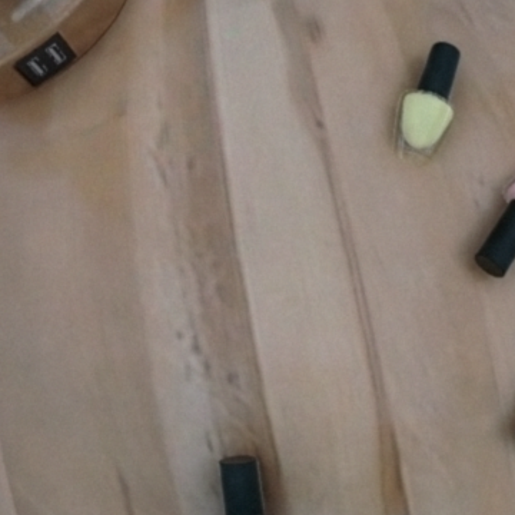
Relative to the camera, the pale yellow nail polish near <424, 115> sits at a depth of 17.0 centimetres.
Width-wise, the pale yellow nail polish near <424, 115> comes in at 2.4 centimetres.
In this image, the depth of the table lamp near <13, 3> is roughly 17.8 centimetres.
